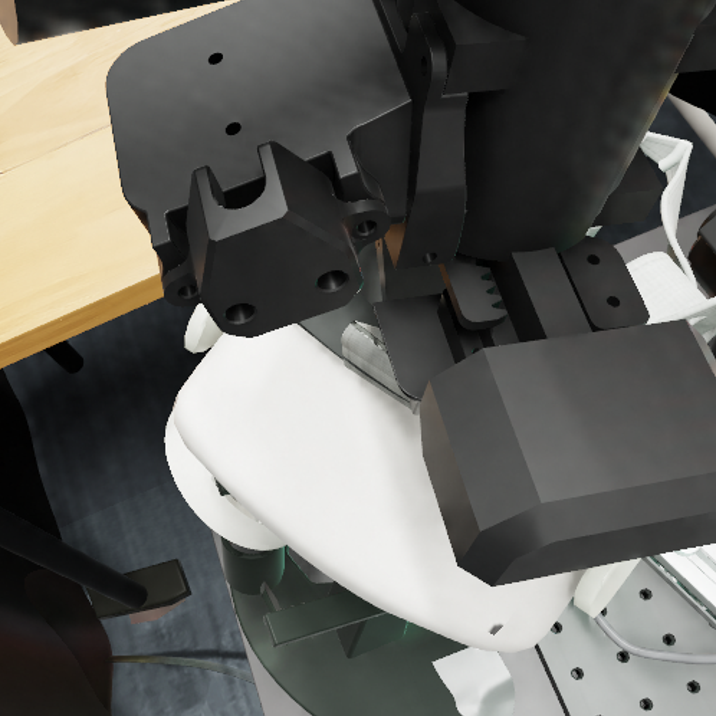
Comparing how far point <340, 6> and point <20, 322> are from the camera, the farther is point <20, 322>.
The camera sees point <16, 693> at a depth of 1.047 meters.
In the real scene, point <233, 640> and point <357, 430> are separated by 1.139 meters, point to point.
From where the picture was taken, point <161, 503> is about 1.451 meters away.
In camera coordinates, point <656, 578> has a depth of 0.475 meters.
